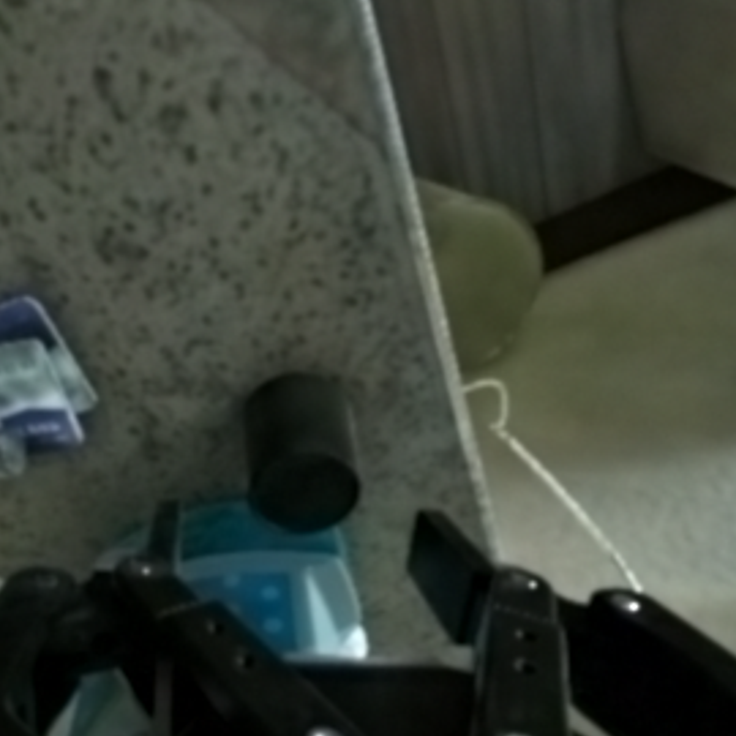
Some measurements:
Operator: Work out how far the black bottle cap at (279, 429) is from the camera's viewpoint. Use cm. Just the number.
Robot: 18.1
Operator: What's the distance to the point at (197, 492) from the camera position (cm)? Just the number.
Robot: 22.4
Operator: What's the depth to the point at (374, 4) (cm)? Just the number.
Robot: 99.5
Operator: Checking: how far is the point at (64, 516) from my camera right now (cm)? Just the number.
Robot: 21.3
Operator: Is the point at (412, 478) farther from the camera than the point at (104, 186), or is it the other way around?
Robot: point at (412, 478)
Operator: How far back from the lens is the point at (273, 282) (cm)? Just the number.
Robot: 19.2
Operator: i need the depth for the point at (622, 282)
Use cm. Just the number.
Robot: 98.0
